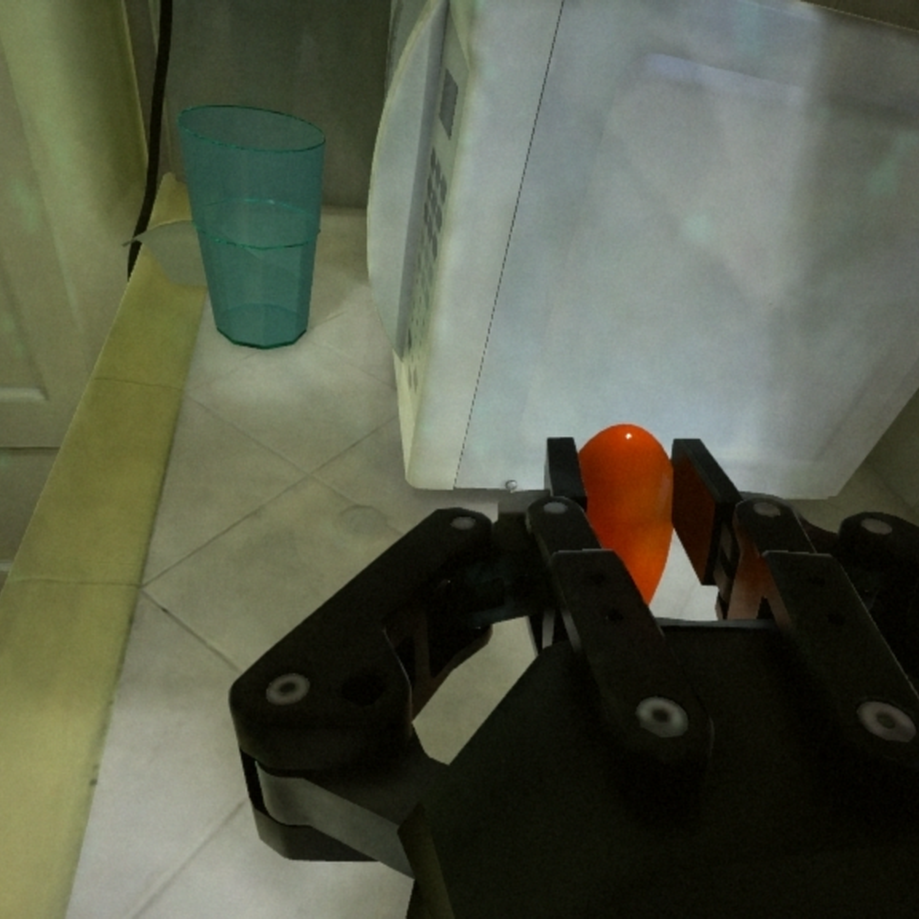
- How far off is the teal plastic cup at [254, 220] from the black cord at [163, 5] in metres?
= 0.218
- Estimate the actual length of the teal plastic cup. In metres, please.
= 0.158
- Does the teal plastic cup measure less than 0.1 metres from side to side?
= yes
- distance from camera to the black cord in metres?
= 0.458
